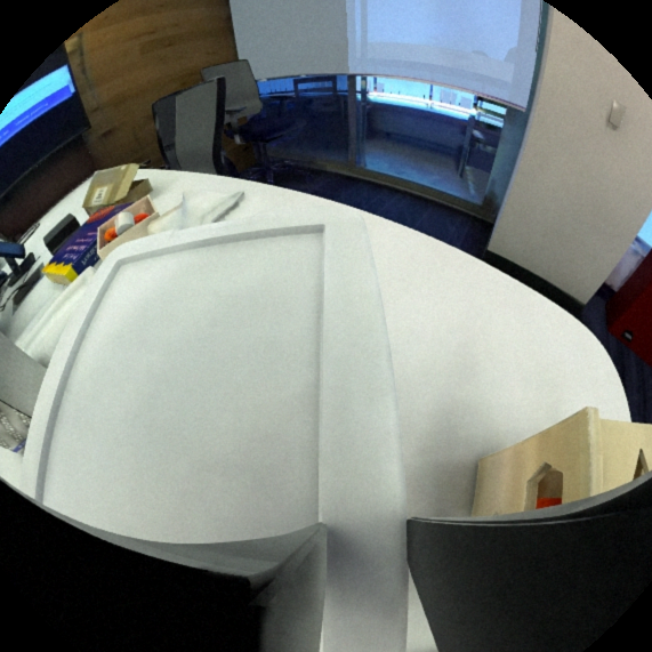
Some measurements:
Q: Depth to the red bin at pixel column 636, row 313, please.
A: 86.5 cm
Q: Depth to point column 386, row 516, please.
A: 6.6 cm
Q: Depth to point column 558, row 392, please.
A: 22.9 cm
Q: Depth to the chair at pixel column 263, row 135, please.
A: 149.8 cm
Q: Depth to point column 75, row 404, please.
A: 10.0 cm
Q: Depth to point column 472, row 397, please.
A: 24.0 cm
